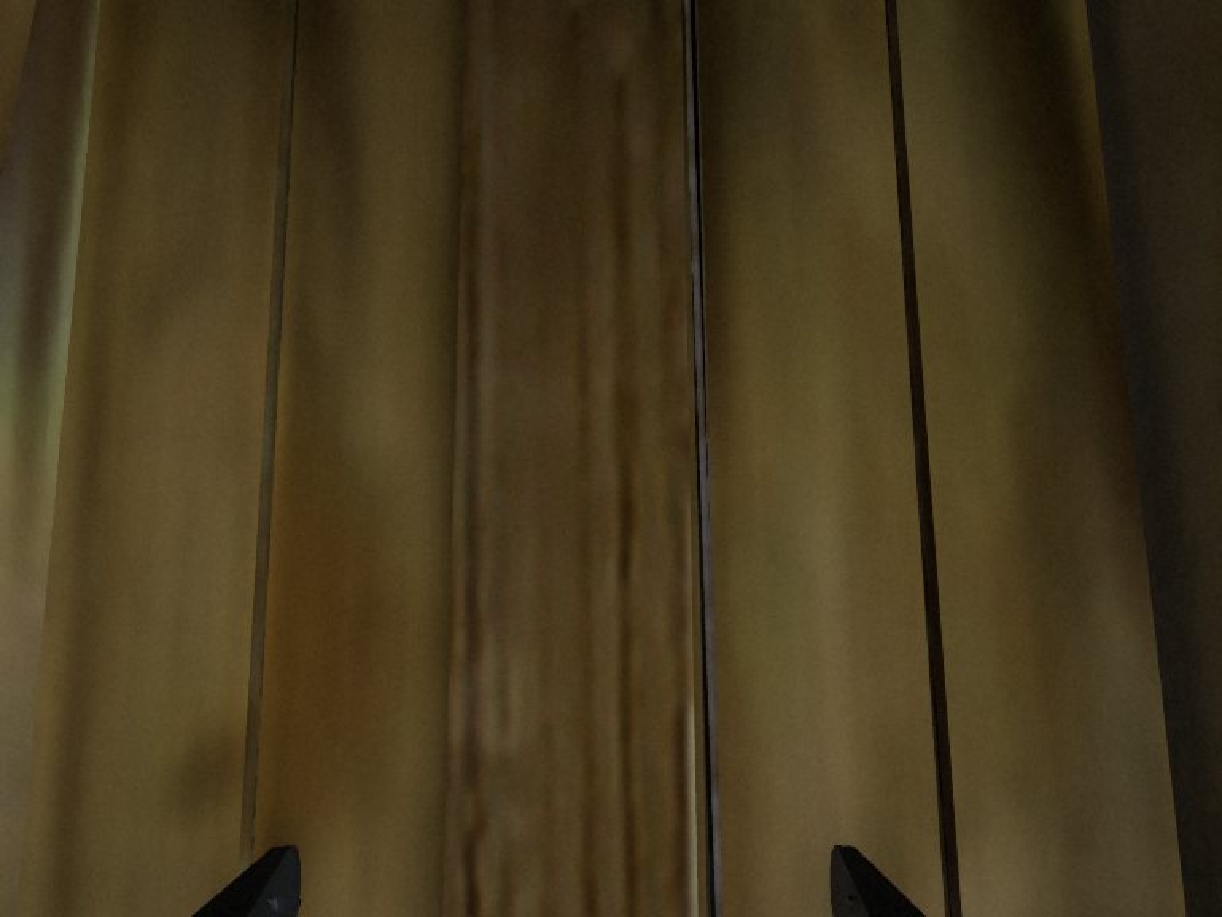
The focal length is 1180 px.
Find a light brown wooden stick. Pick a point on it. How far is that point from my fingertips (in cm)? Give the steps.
Where the fingertips would meet: pixel (571, 863), depth ≈ 11.4 cm
Light brown wooden stick: pixel (568, 175), depth ≈ 16.7 cm
Ahead = object depth − fingertip depth = 16.7 − 11.4 = 5.3 cm
Right of the fingertips ≈ -0.2 cm
Down from the fingertips ≈ -7.9 cm
Distance = √(ahead² + right² + down²) = √(5.3² + (-0.2)² + (-7.9)²) = 9.5 cm
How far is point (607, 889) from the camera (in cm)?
14.7
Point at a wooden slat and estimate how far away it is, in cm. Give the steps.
Pixel: (147, 351)
Edges: (59, 449), (271, 469)
Apparent size = √((271 − 59)² + (469 − 449)²) = 213 px
Physical size ≈ 3.2 cm
Depth = focal length × physical size ÷ apparent size = 1180 × 3.2 ÷ 213 = 17.7 cm
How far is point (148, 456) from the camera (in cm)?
17.7
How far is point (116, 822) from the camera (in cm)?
16.6
